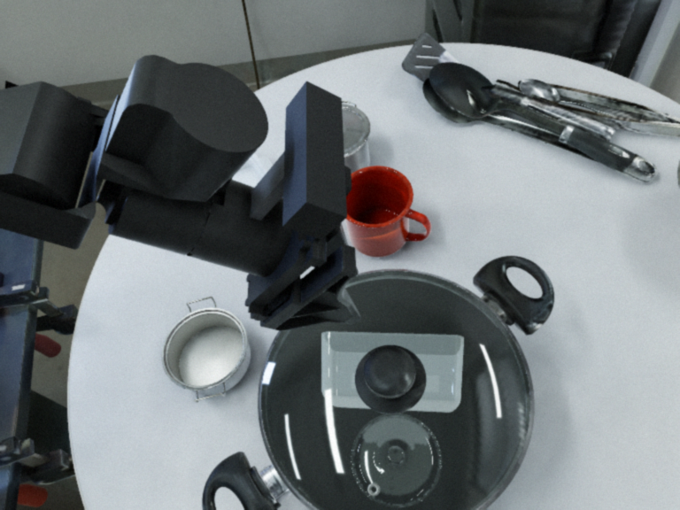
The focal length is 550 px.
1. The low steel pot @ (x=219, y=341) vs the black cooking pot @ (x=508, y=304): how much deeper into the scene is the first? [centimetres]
approx. 13.3 cm
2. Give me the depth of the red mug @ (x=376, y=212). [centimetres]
approx. 74.1 cm
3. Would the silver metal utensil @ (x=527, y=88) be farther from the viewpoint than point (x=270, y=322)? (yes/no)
yes
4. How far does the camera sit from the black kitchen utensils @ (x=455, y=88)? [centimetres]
approx. 81.7 cm
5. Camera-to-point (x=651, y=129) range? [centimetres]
approx. 74.7 cm
